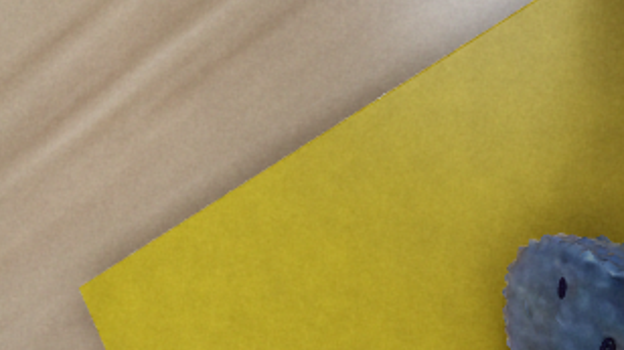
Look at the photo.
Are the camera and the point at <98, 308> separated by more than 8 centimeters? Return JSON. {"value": true}
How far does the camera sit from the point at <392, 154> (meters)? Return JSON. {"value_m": 0.110}
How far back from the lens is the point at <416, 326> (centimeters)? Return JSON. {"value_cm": 10.8}
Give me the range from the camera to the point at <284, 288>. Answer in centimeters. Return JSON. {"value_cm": 11.4}
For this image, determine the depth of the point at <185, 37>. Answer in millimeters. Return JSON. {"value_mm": 128}
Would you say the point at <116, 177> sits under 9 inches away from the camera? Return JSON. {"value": true}
